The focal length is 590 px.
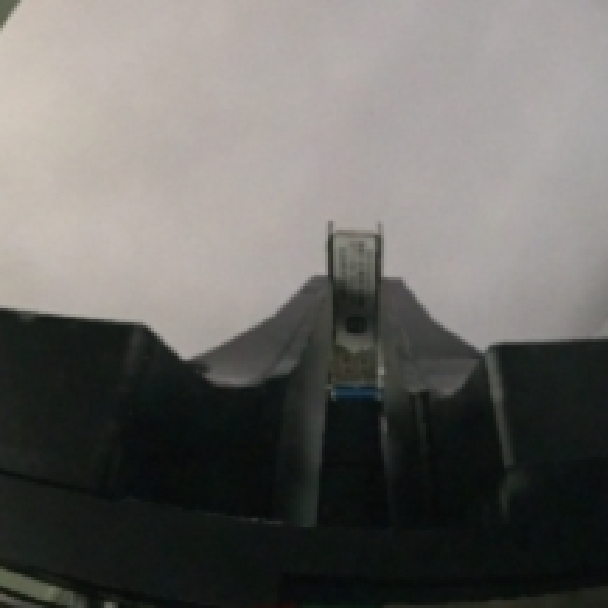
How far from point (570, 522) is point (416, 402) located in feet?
0.132

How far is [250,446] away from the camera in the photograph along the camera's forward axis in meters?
0.069

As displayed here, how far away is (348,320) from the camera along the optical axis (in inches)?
5.98

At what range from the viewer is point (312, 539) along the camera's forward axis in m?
0.029

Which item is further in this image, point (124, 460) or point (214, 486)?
point (214, 486)

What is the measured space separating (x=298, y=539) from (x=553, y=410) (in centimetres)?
1.7

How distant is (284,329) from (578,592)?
0.080 meters

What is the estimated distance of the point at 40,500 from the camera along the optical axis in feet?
0.099

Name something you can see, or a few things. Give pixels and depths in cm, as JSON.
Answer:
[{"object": "silver small module", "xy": [351, 247], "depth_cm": 13.8}]

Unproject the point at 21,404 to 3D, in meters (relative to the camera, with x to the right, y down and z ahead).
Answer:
(-0.018, 0.007, 0.035)

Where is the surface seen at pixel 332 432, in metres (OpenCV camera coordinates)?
(0.013, 0.065, 0.294)

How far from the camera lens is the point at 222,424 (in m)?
0.056

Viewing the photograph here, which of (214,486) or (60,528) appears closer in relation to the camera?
(60,528)

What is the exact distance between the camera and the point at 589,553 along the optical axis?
0.087 ft

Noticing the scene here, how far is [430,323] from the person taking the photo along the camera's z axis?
0.106m

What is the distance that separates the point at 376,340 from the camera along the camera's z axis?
0.155 metres

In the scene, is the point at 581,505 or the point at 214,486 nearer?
the point at 581,505
